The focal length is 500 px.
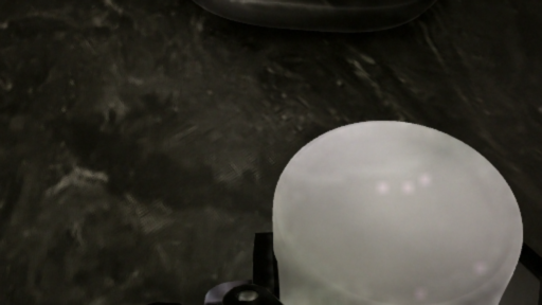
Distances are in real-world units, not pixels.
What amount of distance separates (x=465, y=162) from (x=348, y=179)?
0.109 feet

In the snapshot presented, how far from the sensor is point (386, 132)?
0.15 meters

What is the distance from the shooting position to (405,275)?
118 millimetres

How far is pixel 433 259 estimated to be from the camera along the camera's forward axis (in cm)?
12.0

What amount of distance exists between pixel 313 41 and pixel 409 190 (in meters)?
0.17

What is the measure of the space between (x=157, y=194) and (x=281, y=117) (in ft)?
0.25

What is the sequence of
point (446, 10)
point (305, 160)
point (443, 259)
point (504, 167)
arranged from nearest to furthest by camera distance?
point (443, 259) → point (305, 160) → point (504, 167) → point (446, 10)

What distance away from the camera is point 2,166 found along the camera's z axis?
9.84 inches

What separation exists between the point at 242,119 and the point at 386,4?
0.328 feet

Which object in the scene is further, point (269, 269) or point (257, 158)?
point (257, 158)

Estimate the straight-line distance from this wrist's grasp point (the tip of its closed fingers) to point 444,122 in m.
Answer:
0.13

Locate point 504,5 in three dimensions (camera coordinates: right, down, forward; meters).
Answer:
(0.146, -0.092, 0.311)

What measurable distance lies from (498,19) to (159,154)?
220mm

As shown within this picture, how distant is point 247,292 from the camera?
11.6 centimetres

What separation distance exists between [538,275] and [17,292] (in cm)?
21.2

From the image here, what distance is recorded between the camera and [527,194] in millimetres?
262

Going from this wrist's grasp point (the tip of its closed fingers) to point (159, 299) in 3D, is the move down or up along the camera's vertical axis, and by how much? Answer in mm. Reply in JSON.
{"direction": "down", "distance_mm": 36}

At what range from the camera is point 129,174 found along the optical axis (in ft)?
0.83

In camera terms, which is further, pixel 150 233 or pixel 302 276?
pixel 150 233

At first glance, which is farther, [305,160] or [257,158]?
[257,158]

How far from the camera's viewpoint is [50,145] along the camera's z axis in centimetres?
25.6

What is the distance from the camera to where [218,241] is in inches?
9.54

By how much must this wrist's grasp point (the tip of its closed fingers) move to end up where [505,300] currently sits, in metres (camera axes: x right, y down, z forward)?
(0.033, 0.010, -0.025)

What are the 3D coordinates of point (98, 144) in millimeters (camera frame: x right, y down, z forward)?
(-89, -4, 258)

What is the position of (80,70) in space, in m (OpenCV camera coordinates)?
(-0.105, -0.045, 0.274)

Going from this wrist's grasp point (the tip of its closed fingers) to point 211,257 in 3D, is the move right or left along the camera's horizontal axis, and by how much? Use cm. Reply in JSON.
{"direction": "left", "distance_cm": 6.3}

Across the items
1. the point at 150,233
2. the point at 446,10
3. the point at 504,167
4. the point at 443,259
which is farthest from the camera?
the point at 446,10
